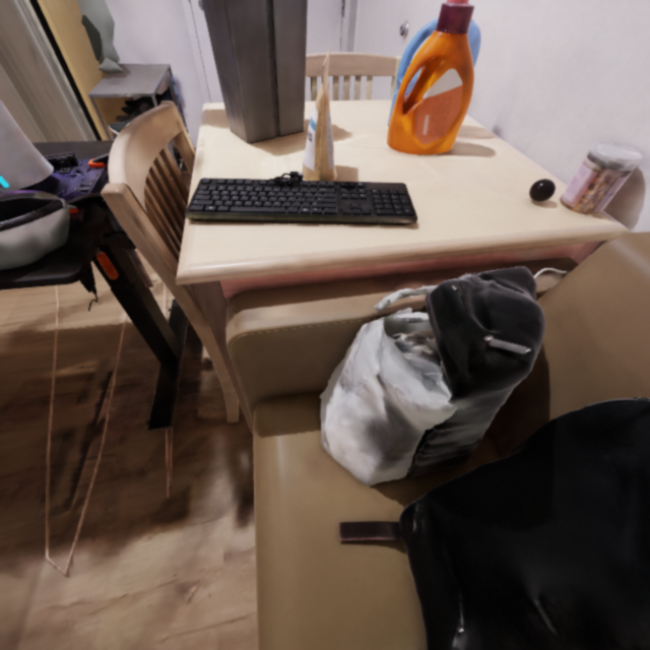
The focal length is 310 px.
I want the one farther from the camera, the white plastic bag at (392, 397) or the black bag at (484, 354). white plastic bag
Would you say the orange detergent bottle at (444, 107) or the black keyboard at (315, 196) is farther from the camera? orange detergent bottle
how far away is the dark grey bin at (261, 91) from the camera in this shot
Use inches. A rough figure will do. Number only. 31
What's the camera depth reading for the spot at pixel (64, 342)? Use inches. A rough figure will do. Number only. 53
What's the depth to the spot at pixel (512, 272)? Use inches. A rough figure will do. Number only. 19
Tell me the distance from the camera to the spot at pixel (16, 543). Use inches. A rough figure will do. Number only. 35
